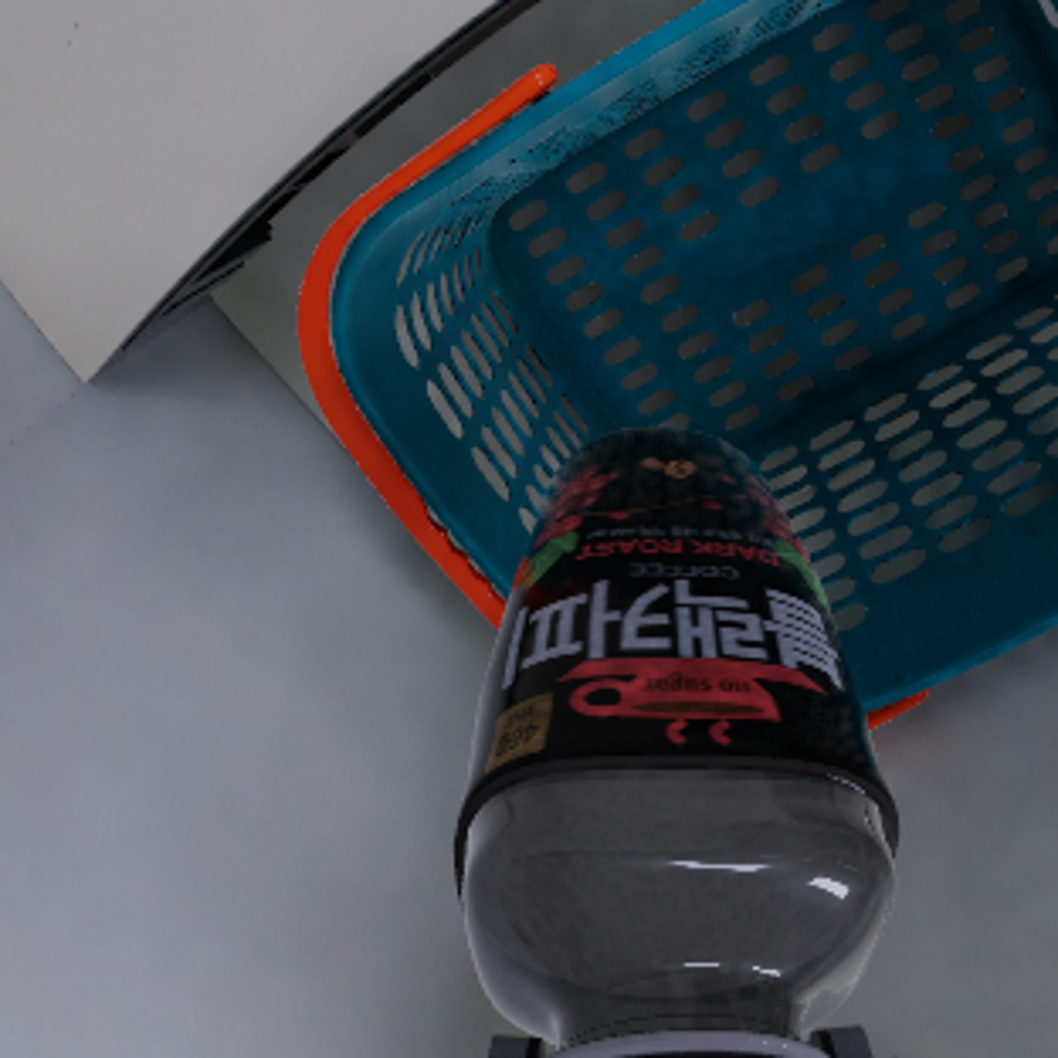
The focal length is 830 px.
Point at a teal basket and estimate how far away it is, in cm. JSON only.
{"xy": [907, 625], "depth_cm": 32.8}
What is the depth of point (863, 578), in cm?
35.9
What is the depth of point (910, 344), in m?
0.442
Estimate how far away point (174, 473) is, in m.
0.338
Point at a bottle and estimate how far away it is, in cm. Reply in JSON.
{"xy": [734, 856], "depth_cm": 9.4}
